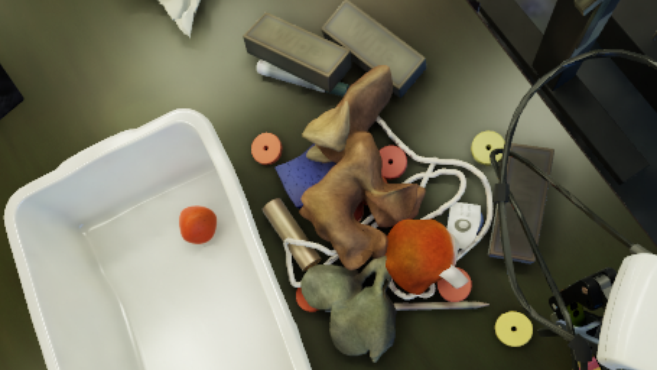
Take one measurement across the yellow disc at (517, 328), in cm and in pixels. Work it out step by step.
True size ≈ 4.0 cm
Opposite edges: (495, 328), (532, 328)
Size in the image = 532 − 495 = 37 px
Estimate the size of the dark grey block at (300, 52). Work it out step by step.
True size ≈ 13.0 cm
Opposite edges: (249, 28), (344, 73)
Size in the image = √((344 − 249)² + (73 − 28)²) = 105 px
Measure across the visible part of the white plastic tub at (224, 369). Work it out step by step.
True size ≈ 26.9 cm
Opposite edges: (42, 351), (268, 261)
Size in the image = √((268 − 42)² + (351 − 261)²) = 243 px
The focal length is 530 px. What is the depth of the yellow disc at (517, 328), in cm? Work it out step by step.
Distance = focal length × true size / size in the image = 530 × 4.0 / 37 = 57.3 cm
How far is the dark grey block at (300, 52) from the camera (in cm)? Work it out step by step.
Distance = focal length × true size / size in the image = 530 × 13.0 / 105 = 65.6 cm
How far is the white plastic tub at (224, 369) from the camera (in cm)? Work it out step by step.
Distance = focal length × true size / size in the image = 530 × 26.9 / 243 = 58.7 cm
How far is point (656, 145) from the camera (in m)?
1.266
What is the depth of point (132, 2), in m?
0.718
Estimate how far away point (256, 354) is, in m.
0.633
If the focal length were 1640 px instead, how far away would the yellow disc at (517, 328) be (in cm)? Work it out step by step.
Distance = focal length × true size / size in the image = 1640 × 4.0 / 37 = 177.3 cm
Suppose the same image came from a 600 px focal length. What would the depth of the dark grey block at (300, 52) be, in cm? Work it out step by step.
Distance = focal length × true size / size in the image = 600 × 13.0 / 105 = 74.3 cm
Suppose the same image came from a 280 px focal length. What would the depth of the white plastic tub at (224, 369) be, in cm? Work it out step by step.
Distance = focal length × true size / size in the image = 280 × 26.9 / 243 = 31.0 cm
